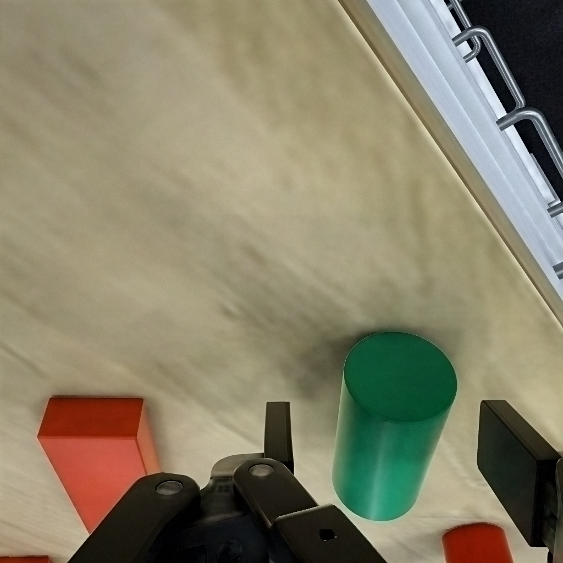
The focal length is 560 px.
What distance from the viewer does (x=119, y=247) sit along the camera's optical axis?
0.443 feet

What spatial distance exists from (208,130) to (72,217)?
0.040 m

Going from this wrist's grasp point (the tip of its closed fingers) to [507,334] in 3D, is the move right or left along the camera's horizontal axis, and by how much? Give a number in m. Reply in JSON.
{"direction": "right", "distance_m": 0.034}

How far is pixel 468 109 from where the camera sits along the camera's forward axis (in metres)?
0.322

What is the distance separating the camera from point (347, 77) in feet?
0.347

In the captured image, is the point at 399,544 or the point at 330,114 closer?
the point at 330,114

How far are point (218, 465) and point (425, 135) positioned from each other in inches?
3.39

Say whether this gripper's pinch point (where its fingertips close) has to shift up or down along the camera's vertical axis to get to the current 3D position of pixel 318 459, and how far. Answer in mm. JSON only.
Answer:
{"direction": "down", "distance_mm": 24}

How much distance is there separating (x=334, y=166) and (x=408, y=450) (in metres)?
0.077

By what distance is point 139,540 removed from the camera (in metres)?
0.096

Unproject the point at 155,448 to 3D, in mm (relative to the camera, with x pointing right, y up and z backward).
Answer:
(-45, -60, -202)

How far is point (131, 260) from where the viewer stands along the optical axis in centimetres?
13.8

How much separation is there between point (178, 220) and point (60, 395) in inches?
3.34

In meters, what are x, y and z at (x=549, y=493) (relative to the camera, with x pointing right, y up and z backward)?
(0.059, -0.046, -0.124)

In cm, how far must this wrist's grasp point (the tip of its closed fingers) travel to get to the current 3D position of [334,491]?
7.7

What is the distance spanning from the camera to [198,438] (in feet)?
0.655

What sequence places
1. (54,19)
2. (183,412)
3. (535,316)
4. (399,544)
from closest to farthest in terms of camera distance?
(54,19) → (535,316) → (183,412) → (399,544)

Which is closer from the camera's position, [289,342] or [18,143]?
[18,143]

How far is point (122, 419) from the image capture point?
0.570 feet

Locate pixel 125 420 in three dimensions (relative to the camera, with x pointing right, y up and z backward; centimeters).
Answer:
(-4.8, -4.3, -17.4)

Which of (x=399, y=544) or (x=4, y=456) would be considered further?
(x=399, y=544)

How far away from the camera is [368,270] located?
0.142 m

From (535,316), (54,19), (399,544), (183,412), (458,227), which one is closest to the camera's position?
(54,19)

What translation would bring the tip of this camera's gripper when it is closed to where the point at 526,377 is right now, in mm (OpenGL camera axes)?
(46, 13, -7)

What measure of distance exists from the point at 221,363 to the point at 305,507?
0.070 m

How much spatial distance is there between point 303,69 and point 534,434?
0.102m

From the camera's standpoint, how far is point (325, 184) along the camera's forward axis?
0.403 feet
